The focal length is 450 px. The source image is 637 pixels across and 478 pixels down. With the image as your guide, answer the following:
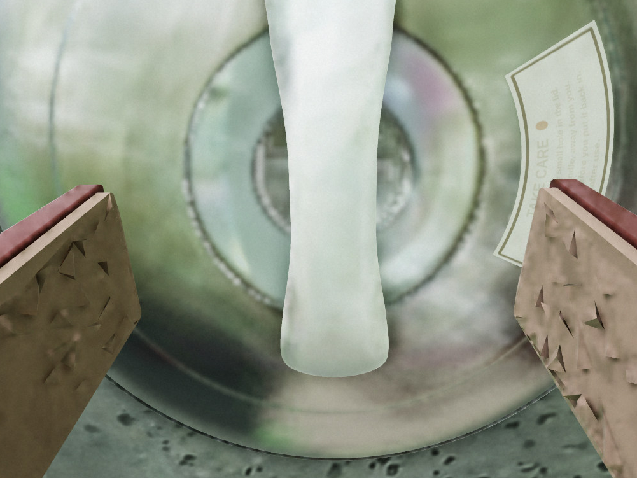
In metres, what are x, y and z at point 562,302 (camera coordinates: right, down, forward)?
(0.031, 0.008, 0.058)

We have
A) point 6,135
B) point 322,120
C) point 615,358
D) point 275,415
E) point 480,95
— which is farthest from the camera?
point 275,415

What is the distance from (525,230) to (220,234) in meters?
0.104

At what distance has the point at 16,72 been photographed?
6.06 inches

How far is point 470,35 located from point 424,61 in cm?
1.5

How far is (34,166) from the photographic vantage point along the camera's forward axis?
6.35 inches

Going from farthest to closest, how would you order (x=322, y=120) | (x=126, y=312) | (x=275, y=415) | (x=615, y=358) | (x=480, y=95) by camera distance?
(x=275, y=415) → (x=480, y=95) → (x=322, y=120) → (x=126, y=312) → (x=615, y=358)

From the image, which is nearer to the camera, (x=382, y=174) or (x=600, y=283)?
(x=600, y=283)

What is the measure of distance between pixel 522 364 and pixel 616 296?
0.149 meters

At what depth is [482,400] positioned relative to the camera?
0.188 meters

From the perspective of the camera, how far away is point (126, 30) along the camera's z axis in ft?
0.460

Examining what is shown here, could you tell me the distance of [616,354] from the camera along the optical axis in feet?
0.153

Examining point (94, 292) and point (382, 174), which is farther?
point (382, 174)

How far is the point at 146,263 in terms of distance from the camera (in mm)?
161

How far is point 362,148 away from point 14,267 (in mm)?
86

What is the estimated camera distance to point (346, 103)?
0.114 meters

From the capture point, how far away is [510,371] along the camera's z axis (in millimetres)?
181

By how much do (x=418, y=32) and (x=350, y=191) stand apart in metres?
0.056

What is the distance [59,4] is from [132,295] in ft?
0.407

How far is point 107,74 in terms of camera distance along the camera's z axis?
0.473 ft

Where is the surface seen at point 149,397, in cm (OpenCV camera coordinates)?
(-7.4, 6.9, 19.8)

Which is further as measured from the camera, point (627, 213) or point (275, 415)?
point (275, 415)

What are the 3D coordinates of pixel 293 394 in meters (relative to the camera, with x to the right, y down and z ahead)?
(-0.010, 0.062, 0.180)
